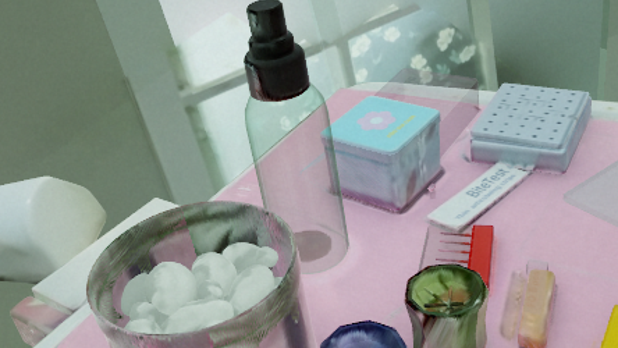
Distance of the light blue square box at pixel (379, 135) from the lens, in centimeters?
37.0
Would you say the spot at pixel (28, 320) or the clear pump spray bottle at pixel (318, 217) is farther from the camera?
spot at pixel (28, 320)
Say which is more distant from the camera: the spot at pixel (471, 337) or the white articulating paper booklet at pixel (471, 202).
white articulating paper booklet at pixel (471, 202)
What depth would a depth sensor at the camera report for the spot at pixel (301, 52), in centimeters?
30.0
Is the light grey bur block at pixel (561, 116) or is the spot at pixel (134, 254) the farther one from the camera?
light grey bur block at pixel (561, 116)
What distance is the spot at pixel (404, 142) from the camera at, in centimeters?
36.1
I need to know which of the spot at pixel (279, 67) and the spot at pixel (409, 116) is farther from the camera.
spot at pixel (409, 116)
Judging from the image, how far is the light blue square box at pixel (379, 135) from the white articulating paper booklet at pixel (471, 202), in centimeters?
5.6
